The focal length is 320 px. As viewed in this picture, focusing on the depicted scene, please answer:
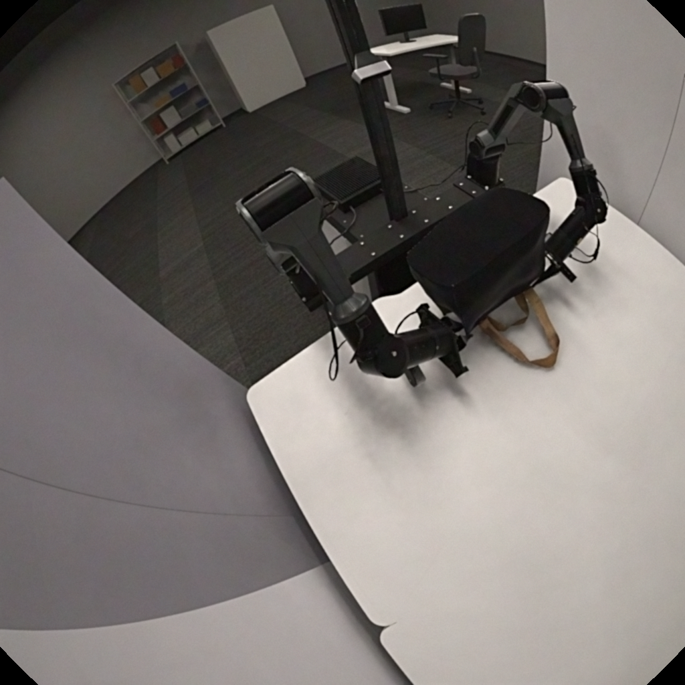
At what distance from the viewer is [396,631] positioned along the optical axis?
1.273 ft

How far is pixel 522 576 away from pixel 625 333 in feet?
1.80

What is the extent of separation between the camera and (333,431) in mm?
612

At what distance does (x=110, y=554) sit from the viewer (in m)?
0.17

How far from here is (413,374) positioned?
559 mm

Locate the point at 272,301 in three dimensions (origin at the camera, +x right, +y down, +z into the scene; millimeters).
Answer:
(-424, -249, 1871)

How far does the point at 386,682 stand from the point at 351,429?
1.663 ft

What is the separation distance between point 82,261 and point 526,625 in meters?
0.98

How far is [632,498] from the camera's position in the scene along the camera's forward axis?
1.188ft

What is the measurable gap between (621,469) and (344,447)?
561 millimetres

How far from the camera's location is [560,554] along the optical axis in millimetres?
372

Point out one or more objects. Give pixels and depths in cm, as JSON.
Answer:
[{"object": "black bag", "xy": [510, 247], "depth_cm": 42.6}]

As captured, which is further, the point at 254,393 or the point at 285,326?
the point at 285,326

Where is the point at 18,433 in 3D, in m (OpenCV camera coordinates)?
(-0.271, 0.076, 0.155)

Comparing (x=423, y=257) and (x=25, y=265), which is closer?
(x=25, y=265)

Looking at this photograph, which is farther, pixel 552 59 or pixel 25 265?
pixel 552 59

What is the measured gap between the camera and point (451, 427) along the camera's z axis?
0.55 metres

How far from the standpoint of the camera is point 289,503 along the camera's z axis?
1.989ft
